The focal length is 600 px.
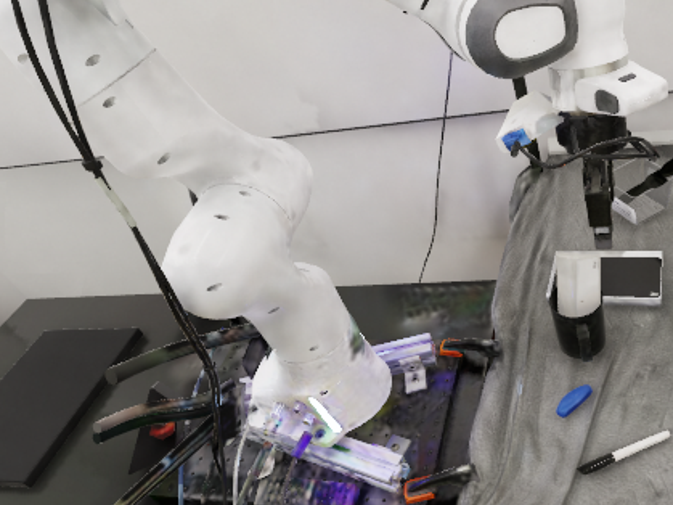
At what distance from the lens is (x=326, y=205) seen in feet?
5.728

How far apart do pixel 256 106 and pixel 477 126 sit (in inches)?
22.17

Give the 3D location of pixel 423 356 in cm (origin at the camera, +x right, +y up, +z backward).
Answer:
(15.0, -16.9, -96.3)

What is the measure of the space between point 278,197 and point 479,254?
106.5 centimetres

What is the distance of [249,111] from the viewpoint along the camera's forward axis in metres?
1.616

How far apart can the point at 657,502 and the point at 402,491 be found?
1.129 ft

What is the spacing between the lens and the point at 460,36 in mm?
601

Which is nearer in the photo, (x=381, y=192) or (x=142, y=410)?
(x=142, y=410)

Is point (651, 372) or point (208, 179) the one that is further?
point (651, 372)

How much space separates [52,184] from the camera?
2.105m

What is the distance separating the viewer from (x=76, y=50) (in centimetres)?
59.6

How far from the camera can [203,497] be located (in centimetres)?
96.0

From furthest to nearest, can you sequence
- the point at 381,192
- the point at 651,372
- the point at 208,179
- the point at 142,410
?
the point at 381,192, the point at 142,410, the point at 651,372, the point at 208,179

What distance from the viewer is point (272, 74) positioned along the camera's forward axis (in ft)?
4.963

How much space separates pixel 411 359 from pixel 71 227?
5.262 feet

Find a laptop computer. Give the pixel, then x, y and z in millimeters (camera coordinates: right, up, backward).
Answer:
(55, 372), at (-524, -240, -1350)

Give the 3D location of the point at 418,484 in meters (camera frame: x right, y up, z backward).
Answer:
(0.120, -0.319, -0.812)

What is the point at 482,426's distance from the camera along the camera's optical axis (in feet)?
2.778

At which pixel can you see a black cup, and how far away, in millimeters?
(587, 341), 815 millimeters
